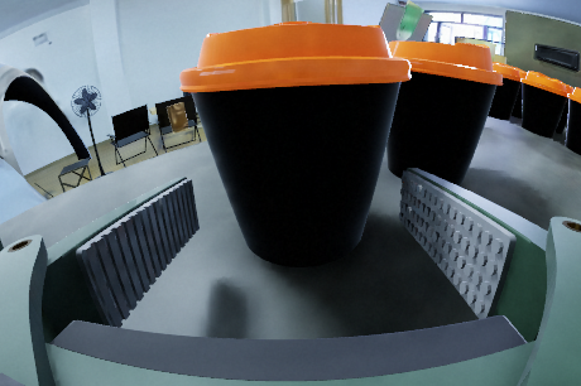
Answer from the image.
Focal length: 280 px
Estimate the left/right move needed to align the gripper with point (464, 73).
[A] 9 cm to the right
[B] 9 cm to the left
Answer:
A
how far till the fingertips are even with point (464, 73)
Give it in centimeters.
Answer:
2 cm
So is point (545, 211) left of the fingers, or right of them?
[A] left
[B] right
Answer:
B
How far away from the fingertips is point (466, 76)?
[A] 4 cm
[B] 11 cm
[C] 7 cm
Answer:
B
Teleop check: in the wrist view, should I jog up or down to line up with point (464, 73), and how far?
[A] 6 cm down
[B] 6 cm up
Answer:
B
